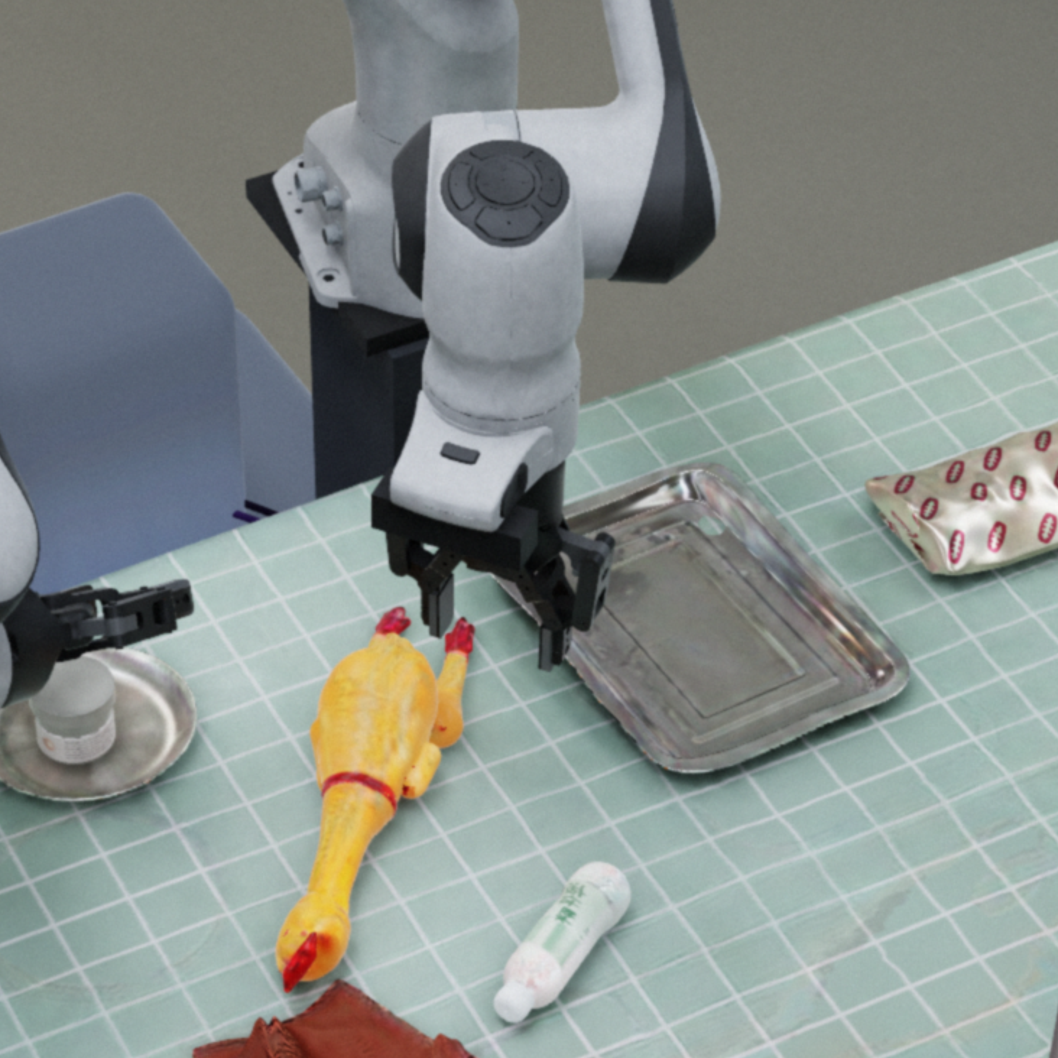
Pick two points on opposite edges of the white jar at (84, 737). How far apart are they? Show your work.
Physical size ≈ 4.8 cm
Edge pixels: (37, 742), (115, 734)
Apparent size = √((115 − 37)² + (742 − 734)²) = 78 px
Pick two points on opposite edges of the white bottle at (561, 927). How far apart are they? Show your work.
Physical size ≈ 3.4 cm
Edge pixels: (545, 914), (589, 950)
Apparent size = √((589 − 545)² + (950 − 914)²) = 57 px
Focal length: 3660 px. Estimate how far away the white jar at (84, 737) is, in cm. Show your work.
Distance from the camera = focal length × physical size / apparent size = 3660 × 4.8 / 78 = 225.2 cm
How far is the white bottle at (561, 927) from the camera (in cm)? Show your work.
Distance from the camera = focal length × physical size / apparent size = 3660 × 3.4 / 57 = 218.3 cm
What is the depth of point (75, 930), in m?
2.163
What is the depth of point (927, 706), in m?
2.304
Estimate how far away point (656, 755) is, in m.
2.251
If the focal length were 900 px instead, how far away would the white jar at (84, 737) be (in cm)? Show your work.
Distance from the camera = focal length × physical size / apparent size = 900 × 4.8 / 78 = 55.4 cm
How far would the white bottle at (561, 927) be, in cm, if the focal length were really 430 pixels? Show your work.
Distance from the camera = focal length × physical size / apparent size = 430 × 3.4 / 57 = 25.6 cm
